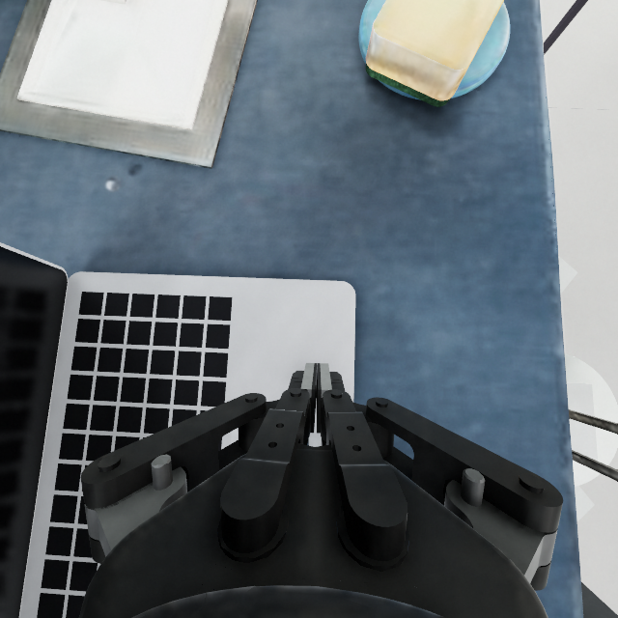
How should the jaws travel relative to themselves to get to the surface at [382, 78] (inches)? Reply in plain English.
Answer:
Move the gripper 1.9 in to the right, 8.1 in up and 3.0 in forward.
Sideways and up-down adjustment to point the claw at the surface at [58, 110] (inches)? Reply in plain English.
Answer:
It needs 8.3 in to the left and 7.6 in up.
How far do I need to slide sideways to line up with the surface at [236, 60] (inches)? Reply in plain English.
Answer:
Approximately 2.6 in to the left.
